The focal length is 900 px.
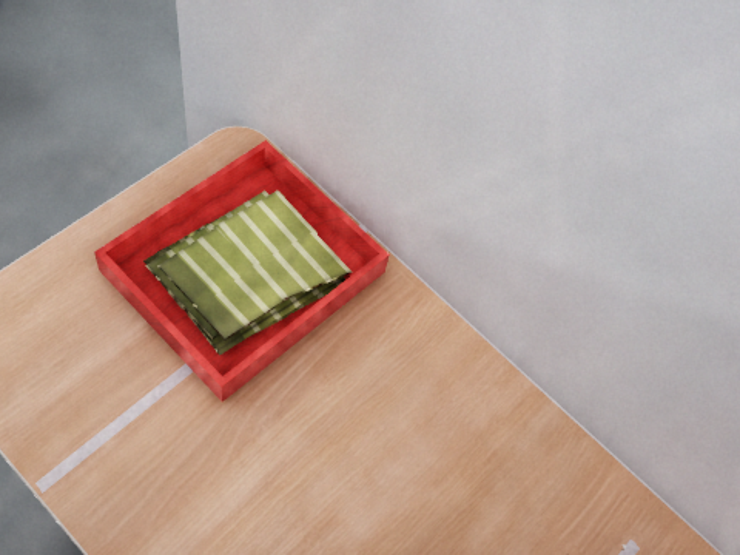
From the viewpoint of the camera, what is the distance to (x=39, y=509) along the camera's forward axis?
1571 mm

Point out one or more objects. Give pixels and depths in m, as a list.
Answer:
- short trousers [248, 247]: 0.995 m
- box [168, 227]: 1.012 m

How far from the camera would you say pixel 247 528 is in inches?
34.04

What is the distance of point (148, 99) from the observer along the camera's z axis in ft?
6.734

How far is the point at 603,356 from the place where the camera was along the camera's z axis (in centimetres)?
86.0

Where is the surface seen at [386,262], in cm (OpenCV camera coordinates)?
(1.8, -1.6, 100.5)

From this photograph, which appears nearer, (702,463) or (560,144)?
(560,144)

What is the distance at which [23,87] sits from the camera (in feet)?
6.652

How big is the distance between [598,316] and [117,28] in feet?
5.474

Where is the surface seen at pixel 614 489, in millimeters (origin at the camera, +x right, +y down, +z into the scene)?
(252, 218, 928)

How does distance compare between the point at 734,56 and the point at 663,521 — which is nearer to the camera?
the point at 734,56

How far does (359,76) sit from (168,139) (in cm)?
120.4

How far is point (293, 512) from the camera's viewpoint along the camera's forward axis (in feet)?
2.878

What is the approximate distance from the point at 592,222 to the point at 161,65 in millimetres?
1572

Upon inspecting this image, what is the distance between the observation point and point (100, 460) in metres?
0.881

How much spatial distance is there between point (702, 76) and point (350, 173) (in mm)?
481

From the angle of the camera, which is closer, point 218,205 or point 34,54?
point 218,205

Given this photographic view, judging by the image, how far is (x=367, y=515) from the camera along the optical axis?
88.4 cm
